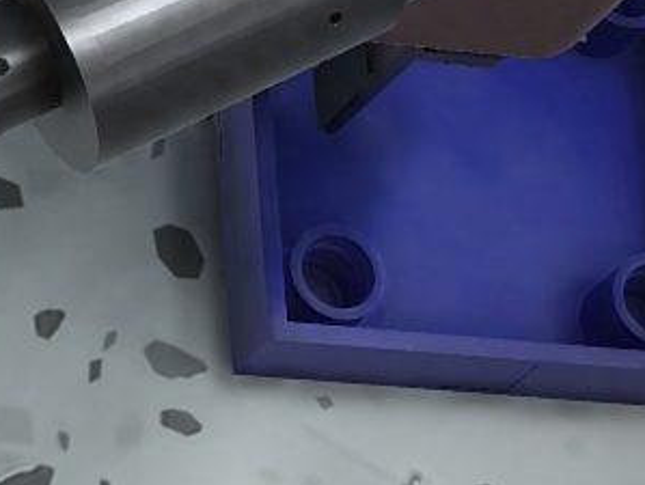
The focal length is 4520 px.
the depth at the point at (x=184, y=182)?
1.5 m
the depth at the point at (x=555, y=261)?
1.5 m
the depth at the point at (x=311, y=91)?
1.5 m
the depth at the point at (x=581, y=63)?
1.5 m
